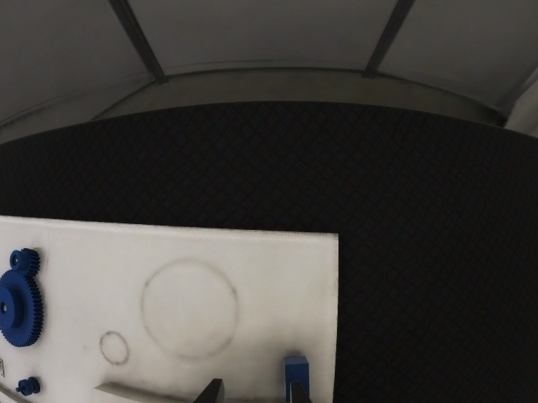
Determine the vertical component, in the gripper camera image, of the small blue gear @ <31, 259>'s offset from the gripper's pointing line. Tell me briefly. 3.6 cm up in the wrist view.
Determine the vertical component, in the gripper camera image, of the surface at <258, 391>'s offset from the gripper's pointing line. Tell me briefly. 3.2 cm down in the wrist view.
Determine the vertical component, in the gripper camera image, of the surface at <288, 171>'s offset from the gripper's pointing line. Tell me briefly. 8.5 cm up in the wrist view.
